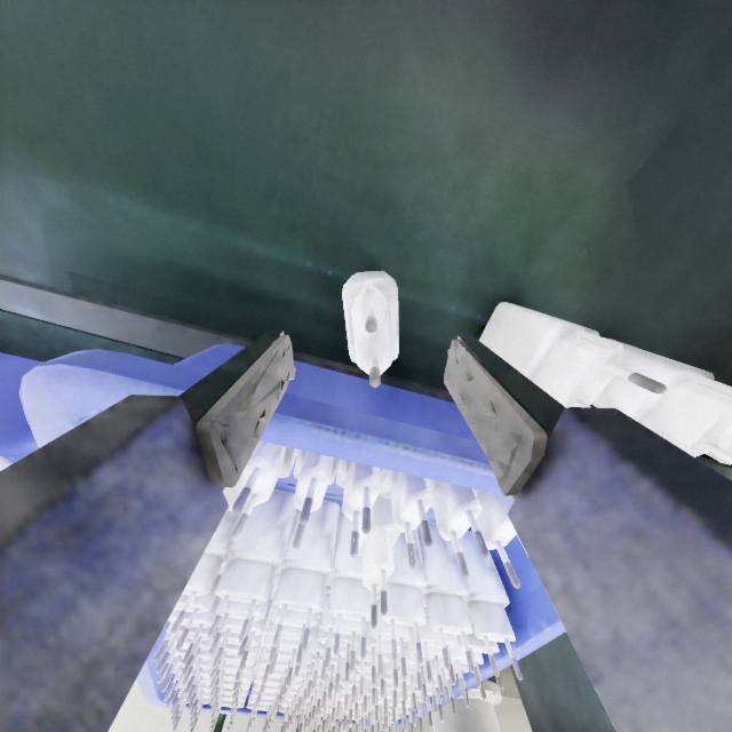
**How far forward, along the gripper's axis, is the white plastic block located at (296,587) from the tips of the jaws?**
~0.7 centimeters.

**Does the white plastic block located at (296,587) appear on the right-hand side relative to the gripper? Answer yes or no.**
No.

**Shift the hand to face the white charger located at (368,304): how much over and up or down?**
Left: 0.0 centimeters, up: 1.2 centimeters.

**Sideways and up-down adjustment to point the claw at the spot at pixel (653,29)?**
Right: 12.5 centimeters, up: 11.5 centimeters.

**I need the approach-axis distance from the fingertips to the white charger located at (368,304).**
~1.9 centimeters.

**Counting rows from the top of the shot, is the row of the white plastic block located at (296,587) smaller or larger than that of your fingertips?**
Larger.

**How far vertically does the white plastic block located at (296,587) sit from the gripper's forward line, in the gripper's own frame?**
Down: 18.9 centimeters.

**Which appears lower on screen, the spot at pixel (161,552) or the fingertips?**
The spot at pixel (161,552).

